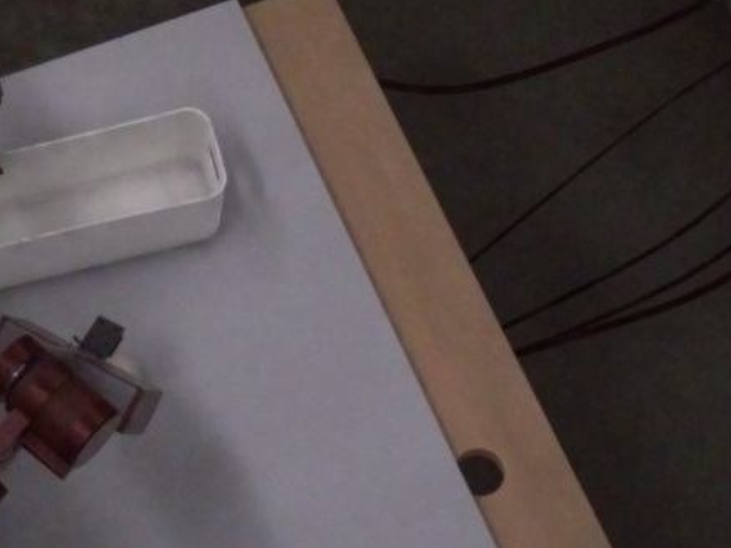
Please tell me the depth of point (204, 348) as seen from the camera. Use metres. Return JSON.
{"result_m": 2.52}
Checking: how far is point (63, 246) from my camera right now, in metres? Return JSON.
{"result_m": 2.49}
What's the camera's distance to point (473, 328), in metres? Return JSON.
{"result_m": 2.56}
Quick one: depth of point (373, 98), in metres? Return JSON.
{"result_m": 2.67}
